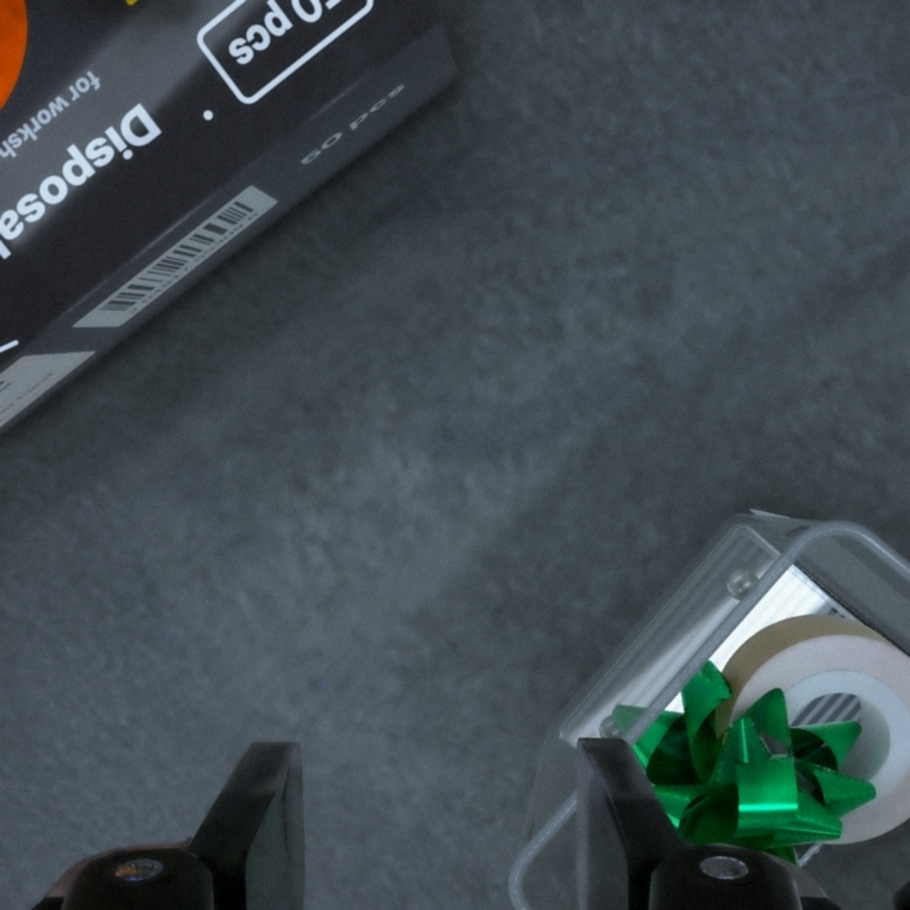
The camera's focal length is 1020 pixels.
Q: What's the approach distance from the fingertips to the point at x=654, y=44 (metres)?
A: 0.127m
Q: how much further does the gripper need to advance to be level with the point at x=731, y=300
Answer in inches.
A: 5.2in
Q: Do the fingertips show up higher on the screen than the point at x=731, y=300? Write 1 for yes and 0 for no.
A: 0
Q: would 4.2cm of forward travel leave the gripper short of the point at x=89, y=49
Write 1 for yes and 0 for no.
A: 1
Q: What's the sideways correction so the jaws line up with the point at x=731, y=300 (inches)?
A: right: 2.9in
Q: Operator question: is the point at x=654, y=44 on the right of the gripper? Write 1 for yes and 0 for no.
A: 1
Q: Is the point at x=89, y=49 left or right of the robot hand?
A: left
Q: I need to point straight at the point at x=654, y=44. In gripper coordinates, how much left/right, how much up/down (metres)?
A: right: 0.051m and up: 0.146m
